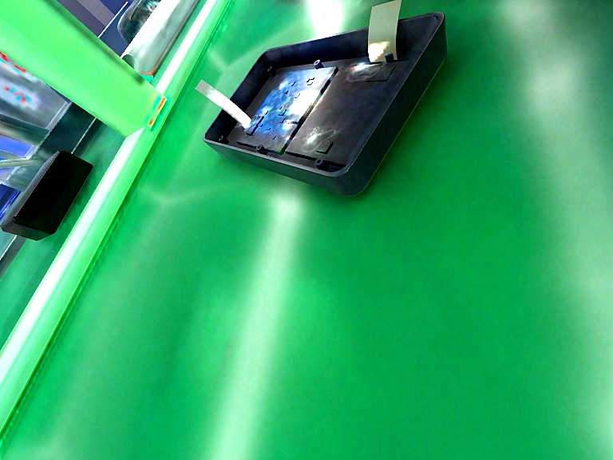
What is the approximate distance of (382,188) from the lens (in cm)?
9.4

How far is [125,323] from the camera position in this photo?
0.487 ft

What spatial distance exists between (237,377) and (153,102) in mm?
289

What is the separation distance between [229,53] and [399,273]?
0.981 ft

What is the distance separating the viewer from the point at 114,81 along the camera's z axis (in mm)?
236

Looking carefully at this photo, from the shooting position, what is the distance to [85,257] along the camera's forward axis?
20.9cm

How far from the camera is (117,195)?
0.760ft

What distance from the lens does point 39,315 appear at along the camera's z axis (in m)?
0.184

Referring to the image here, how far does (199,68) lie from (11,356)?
0.323 metres

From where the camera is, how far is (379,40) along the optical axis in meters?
0.110

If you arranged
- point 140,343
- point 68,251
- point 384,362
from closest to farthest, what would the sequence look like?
point 384,362
point 140,343
point 68,251

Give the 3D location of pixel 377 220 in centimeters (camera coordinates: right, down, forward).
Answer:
(2.5, -0.4, 8.9)

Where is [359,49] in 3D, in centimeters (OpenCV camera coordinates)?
(2.7, -9.1, 12.5)

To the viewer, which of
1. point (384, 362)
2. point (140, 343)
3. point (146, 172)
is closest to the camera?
point (384, 362)

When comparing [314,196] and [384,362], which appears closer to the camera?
[384,362]

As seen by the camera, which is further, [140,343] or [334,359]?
[140,343]

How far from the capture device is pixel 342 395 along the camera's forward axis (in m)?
0.071

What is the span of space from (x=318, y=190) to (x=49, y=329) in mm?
232

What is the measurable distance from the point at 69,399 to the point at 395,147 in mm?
222

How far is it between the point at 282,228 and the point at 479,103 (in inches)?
3.44

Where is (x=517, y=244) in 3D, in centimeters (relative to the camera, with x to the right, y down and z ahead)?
(5.5, 0.4, 6.5)

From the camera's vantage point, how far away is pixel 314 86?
136 millimetres
